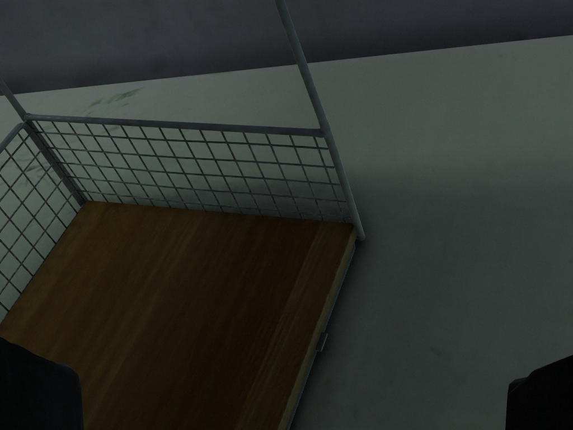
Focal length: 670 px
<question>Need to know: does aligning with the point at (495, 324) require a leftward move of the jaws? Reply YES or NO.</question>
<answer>NO</answer>
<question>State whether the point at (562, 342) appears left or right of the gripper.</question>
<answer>Right</answer>
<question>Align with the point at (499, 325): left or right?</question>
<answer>Right</answer>
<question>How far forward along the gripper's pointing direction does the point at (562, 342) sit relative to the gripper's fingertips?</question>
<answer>18.1 centimetres</answer>
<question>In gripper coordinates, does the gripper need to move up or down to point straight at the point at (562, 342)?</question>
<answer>Down</answer>
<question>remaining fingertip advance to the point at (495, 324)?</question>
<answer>19.8 centimetres</answer>
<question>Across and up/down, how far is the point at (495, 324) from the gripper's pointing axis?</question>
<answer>Right by 9.8 centimetres, then down by 10.7 centimetres</answer>
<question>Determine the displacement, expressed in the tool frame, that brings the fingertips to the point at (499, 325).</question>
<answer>Right by 9.9 centimetres, then down by 10.7 centimetres, then forward by 19.7 centimetres</answer>
